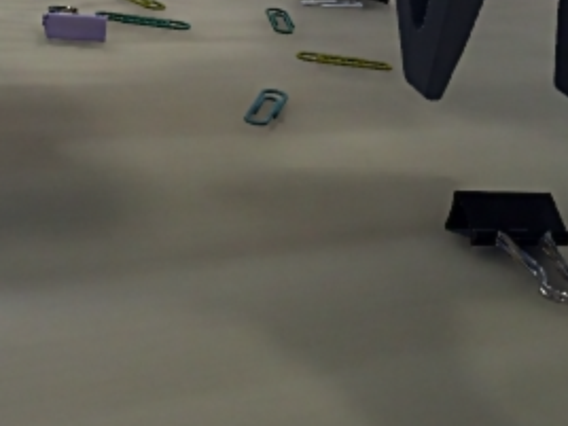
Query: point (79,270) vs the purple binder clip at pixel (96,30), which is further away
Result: The purple binder clip at pixel (96,30).
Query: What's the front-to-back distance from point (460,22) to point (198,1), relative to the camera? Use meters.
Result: Approx. 0.207 m.
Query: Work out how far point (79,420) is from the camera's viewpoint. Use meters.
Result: Approx. 0.187 m.
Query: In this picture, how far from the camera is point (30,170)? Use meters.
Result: Approx. 0.278 m.
